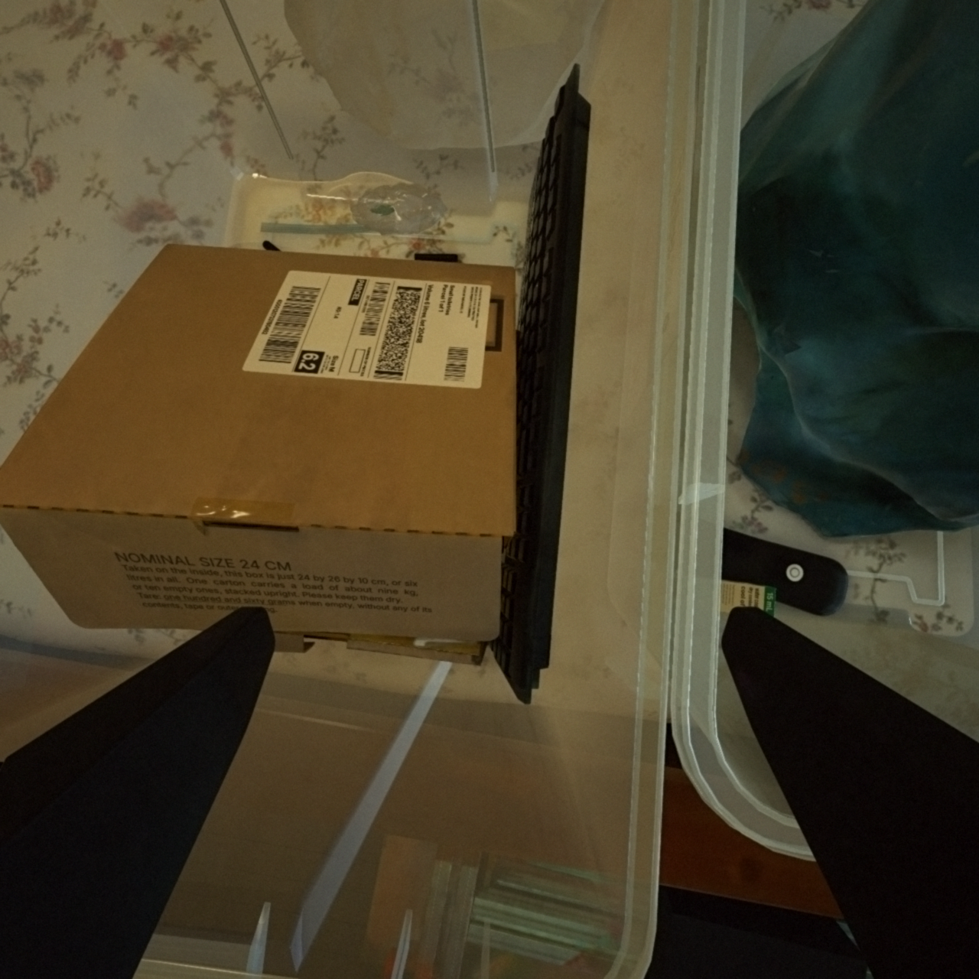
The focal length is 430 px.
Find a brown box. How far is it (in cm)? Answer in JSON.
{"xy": [385, 349], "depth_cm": 28.7}
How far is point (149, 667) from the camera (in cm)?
6.3
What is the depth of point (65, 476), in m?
0.233
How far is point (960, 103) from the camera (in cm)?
14.6
